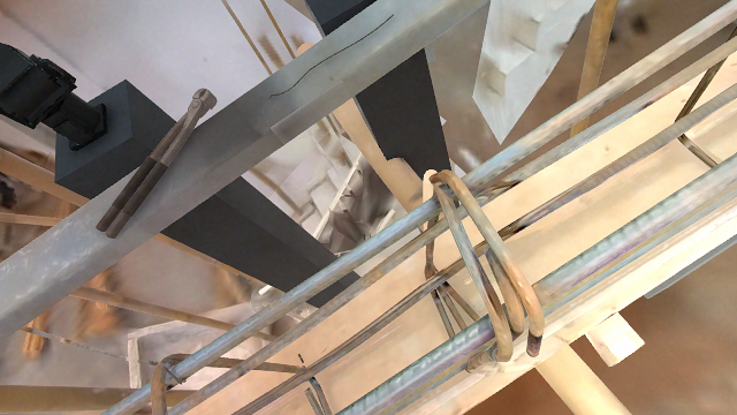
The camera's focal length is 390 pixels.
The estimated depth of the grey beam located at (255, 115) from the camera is 513 millimeters.
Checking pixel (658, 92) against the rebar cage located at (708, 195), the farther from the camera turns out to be pixel (658, 92).
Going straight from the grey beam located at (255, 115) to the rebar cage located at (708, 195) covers 464 millimeters.
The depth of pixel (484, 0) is 519 millimeters.
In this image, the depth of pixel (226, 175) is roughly 513 millimeters.
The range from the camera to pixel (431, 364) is 213 millimeters.
